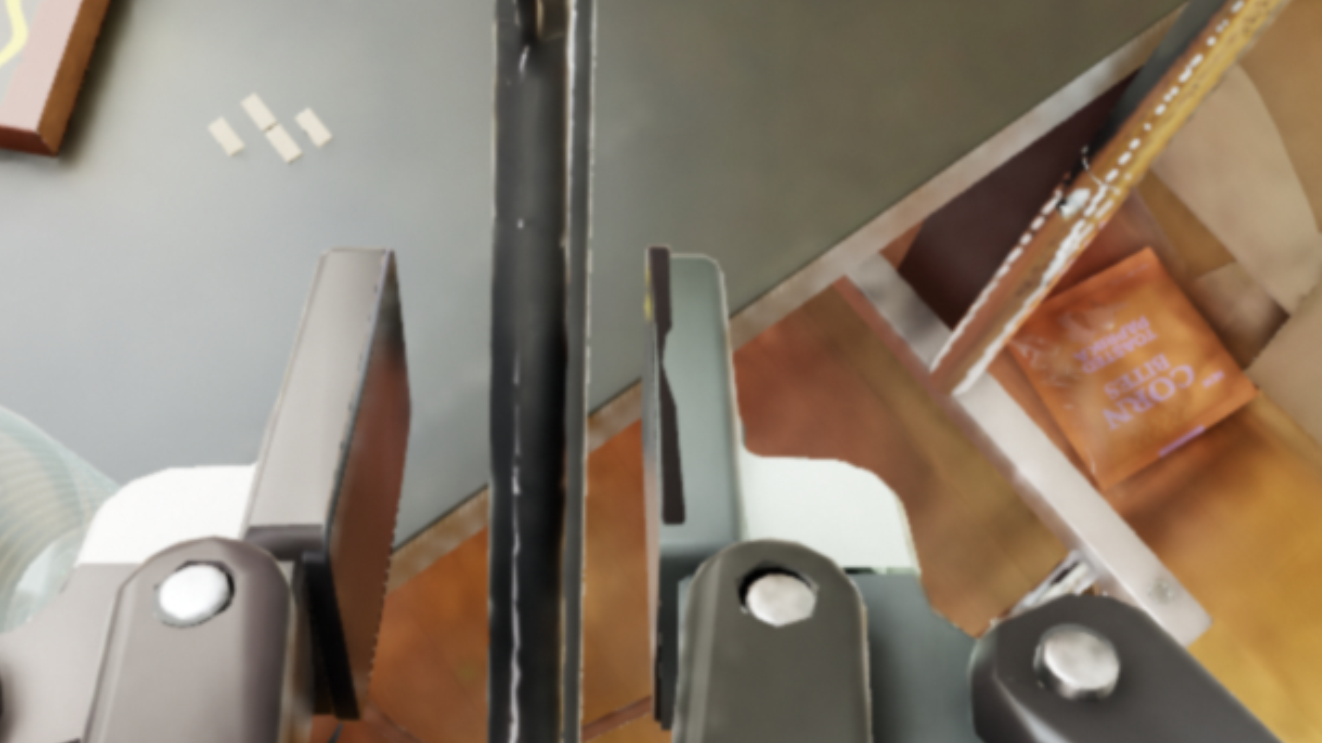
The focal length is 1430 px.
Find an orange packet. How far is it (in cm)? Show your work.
Location: (1164, 386)
Opposite edges: (1077, 283), (1182, 443)
Apparent span = sqrt((1182 - 1077)**2 + (443 - 283)**2) = 191 px
Physical span ~ 11.6 cm
Distance from the camera = focal length * physical span / apparent span = 1430 * 11.6 / 191 = 86.8 cm
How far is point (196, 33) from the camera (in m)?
0.491
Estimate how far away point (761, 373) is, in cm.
91.1
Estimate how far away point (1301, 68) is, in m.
0.705
